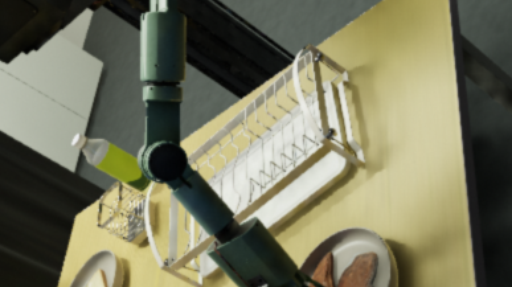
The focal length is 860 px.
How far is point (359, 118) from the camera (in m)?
1.475
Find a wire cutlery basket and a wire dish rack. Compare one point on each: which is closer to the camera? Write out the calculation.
Wire cutlery basket: at (139, 232), depth ≈ 188.4 cm
Wire dish rack: at (331, 134), depth ≈ 136.8 cm
Compare the depths: 136.8 < 188.4
Closer: wire dish rack
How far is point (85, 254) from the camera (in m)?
2.083
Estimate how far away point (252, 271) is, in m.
1.189
